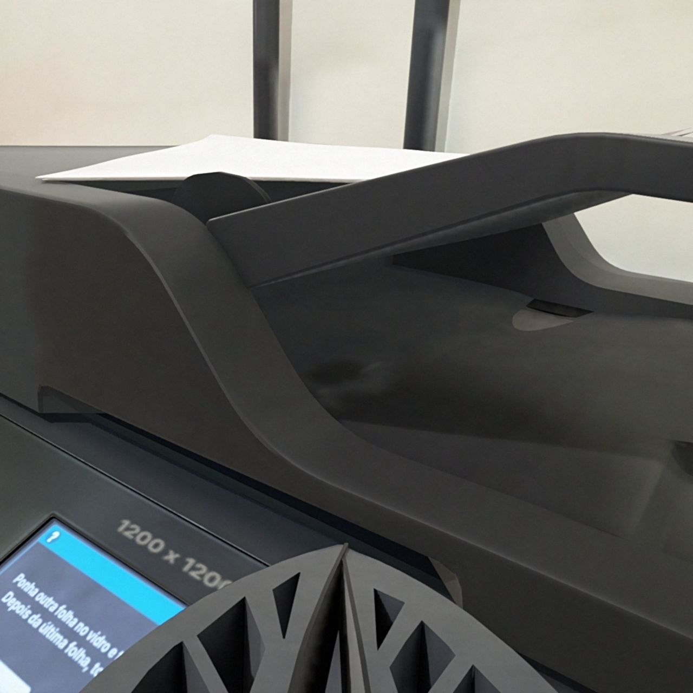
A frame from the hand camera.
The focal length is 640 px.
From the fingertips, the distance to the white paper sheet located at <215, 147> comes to 0.339 m.
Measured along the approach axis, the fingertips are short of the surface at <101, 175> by 0.109 m.
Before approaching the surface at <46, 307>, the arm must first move 0.092 m left and 0.042 m up.
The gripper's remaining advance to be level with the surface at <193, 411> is 0.057 m.
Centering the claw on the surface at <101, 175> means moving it 0.081 m left and 0.082 m up.
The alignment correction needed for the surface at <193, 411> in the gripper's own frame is 0.040 m left and 0.019 m up.
